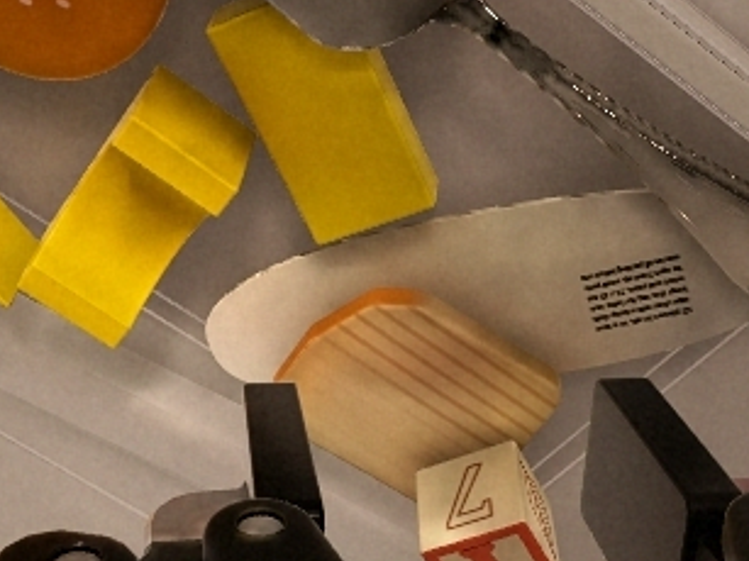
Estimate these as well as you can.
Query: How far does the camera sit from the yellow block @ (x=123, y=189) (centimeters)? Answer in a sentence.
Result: The image puts the yellow block @ (x=123, y=189) at a depth of 31.6 cm.
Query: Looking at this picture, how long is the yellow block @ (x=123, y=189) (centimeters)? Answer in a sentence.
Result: Measured end to end, the yellow block @ (x=123, y=189) is approximately 6.5 cm.
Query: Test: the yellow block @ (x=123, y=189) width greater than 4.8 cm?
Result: No
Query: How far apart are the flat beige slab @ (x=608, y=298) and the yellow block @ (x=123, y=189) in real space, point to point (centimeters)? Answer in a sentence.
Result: Going straight from the flat beige slab @ (x=608, y=298) to the yellow block @ (x=123, y=189) covers 12.5 cm.
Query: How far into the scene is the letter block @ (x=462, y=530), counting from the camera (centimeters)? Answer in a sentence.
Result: The letter block @ (x=462, y=530) appears at a camera distance of 34.1 cm.
